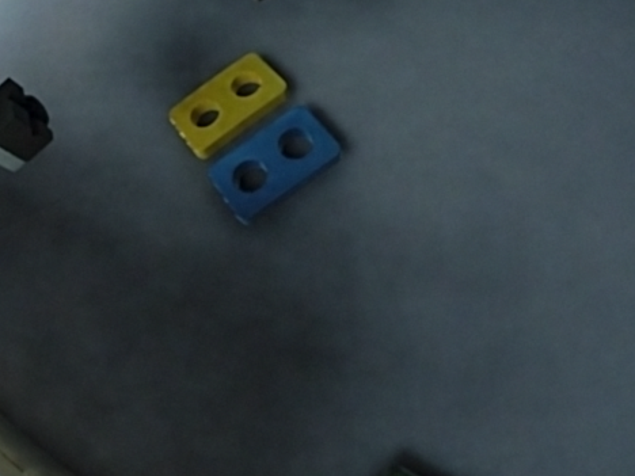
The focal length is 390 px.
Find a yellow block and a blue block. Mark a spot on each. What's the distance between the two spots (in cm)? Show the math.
Yellow block: pixel (182, 114), depth ≈ 14.5 cm
Blue block: pixel (289, 176), depth ≈ 13.4 cm
Offset in the image plane ≈ 5.2 cm
Depth offset = 14.5 - 13.4 = 1.1 cm
Distance = √(offset in the image plane² + depth offset²) = √(5.2² + 1.1²) = 5.3 cm
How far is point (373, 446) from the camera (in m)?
0.119
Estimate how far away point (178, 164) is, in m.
0.150
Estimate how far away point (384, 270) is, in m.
0.132
